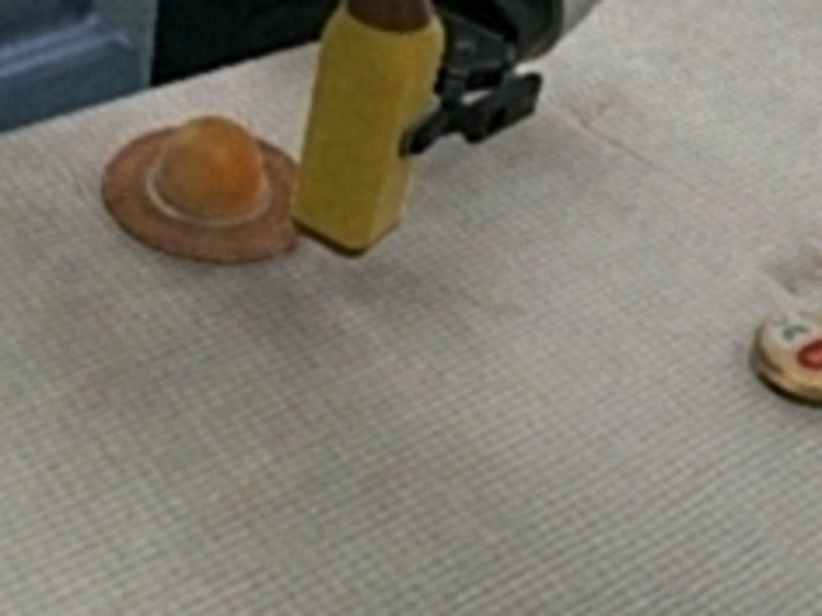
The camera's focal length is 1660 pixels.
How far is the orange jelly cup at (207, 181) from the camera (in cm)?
116.1
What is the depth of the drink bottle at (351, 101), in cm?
96.2
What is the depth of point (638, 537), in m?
1.019
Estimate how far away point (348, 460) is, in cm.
103.7
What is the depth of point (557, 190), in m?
1.261
